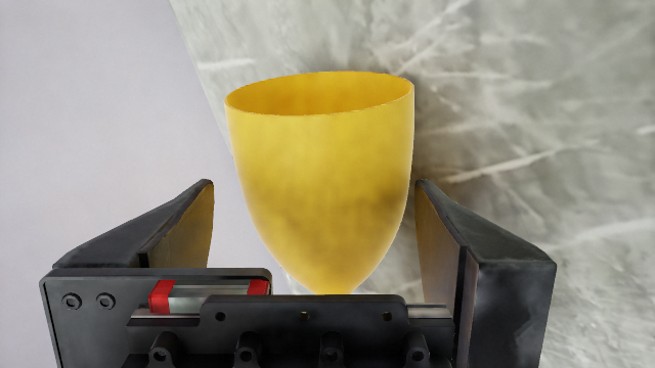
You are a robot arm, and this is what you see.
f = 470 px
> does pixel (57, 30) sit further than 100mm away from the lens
yes
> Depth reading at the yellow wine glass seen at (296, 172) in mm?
177mm
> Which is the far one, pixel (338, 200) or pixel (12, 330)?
pixel (12, 330)
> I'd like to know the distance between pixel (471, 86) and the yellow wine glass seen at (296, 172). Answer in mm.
85mm
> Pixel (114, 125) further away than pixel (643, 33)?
yes
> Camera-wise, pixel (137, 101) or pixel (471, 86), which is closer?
pixel (471, 86)
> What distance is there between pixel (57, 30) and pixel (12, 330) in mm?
172mm
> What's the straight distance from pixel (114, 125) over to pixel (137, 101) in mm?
23mm
